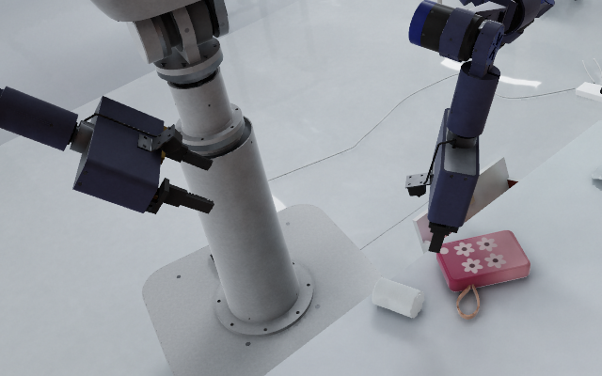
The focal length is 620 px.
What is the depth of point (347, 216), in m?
2.171
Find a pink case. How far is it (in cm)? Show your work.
Pixel: (468, 270)
Edges: (447, 284), (524, 253)
Size in the image = sqrt((524 - 447)^2 + (284 - 253)^2) = 83 px
Physical size: about 13.1 cm
Depth = focal length * physical size / size in the image = 620 * 13.1 / 83 = 97.9 cm
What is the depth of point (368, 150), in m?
2.440
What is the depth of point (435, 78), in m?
2.757
